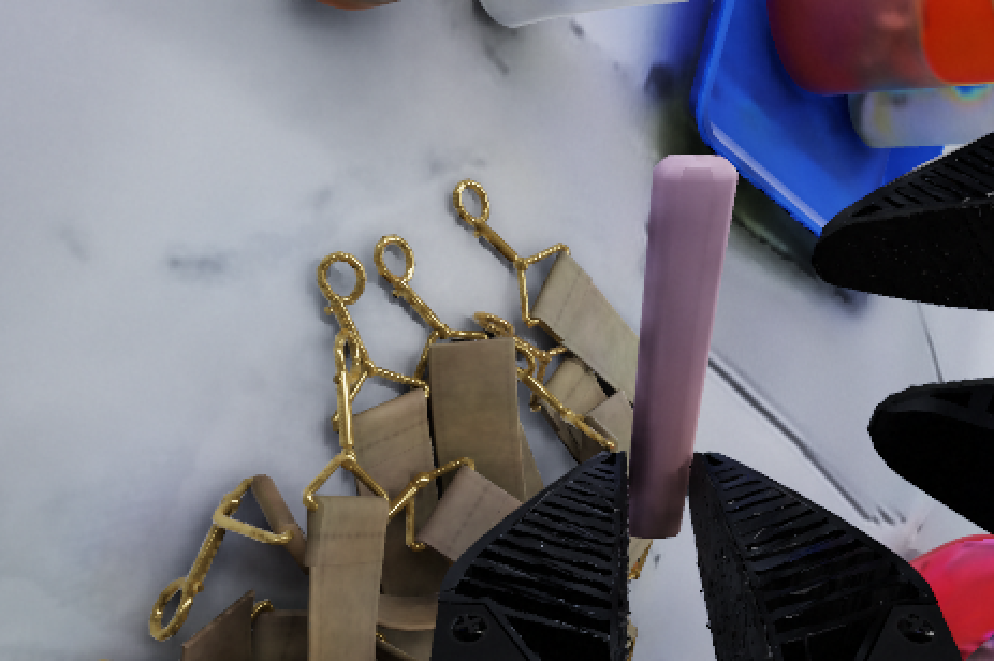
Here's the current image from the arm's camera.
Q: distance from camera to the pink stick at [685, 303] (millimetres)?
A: I'd say 130 mm.
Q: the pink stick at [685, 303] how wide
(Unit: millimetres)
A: About 12 mm, judging by the image.
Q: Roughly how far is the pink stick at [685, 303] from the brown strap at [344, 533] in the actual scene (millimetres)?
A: About 176 mm, straight-line.
